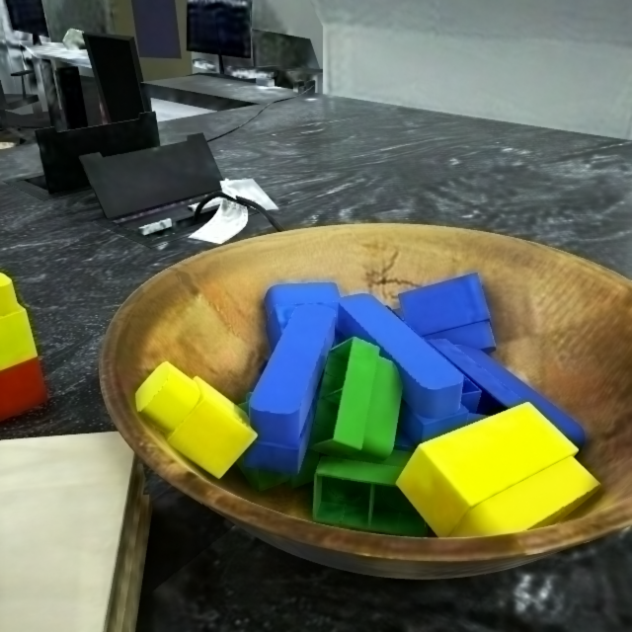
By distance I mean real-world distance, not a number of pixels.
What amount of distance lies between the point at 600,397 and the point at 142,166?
66.6cm

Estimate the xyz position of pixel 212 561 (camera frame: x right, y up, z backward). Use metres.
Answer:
(-0.055, -0.132, -0.334)

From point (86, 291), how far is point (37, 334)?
0.281ft

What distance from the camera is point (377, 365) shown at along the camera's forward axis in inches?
14.37

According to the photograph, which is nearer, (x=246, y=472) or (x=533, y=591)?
(x=533, y=591)

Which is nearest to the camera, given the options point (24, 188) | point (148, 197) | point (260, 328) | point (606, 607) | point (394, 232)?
point (606, 607)

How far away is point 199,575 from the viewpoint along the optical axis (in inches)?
12.86

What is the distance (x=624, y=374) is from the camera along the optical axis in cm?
39.3

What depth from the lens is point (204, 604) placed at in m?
0.311

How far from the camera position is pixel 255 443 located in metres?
0.336

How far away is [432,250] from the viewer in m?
0.522

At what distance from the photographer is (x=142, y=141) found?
979 mm

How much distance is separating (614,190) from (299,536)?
86.0cm

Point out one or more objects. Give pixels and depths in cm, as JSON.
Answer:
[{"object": "small yellow toy brick", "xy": [207, 421], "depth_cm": 32.1}, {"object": "blue toy brick", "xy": [281, 383], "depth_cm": 34.8}, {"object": "short blue brick", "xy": [463, 318], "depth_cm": 47.2}, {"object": "red-orange toy brick", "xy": [23, 384], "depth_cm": 44.2}, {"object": "black flat panel", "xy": [195, 162], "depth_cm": 90.2}, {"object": "green toy brick", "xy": [346, 394], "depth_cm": 34.7}]

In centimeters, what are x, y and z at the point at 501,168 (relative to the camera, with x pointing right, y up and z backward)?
(30.4, 24.3, -102.5)

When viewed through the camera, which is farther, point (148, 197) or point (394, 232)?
point (148, 197)

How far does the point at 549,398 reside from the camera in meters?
0.439

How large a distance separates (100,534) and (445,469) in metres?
0.160
